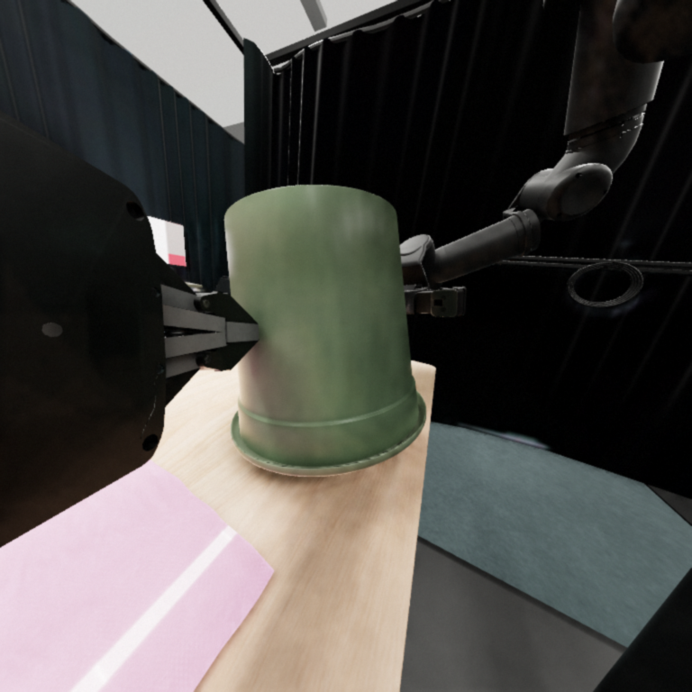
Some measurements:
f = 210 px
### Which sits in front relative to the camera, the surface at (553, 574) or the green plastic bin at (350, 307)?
The green plastic bin at (350, 307)

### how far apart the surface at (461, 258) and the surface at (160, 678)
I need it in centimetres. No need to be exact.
56cm

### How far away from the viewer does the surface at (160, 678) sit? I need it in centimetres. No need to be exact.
9cm

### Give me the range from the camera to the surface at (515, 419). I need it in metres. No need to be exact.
1.26m

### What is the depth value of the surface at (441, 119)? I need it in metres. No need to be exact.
1.07m

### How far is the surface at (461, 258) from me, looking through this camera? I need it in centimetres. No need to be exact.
43cm

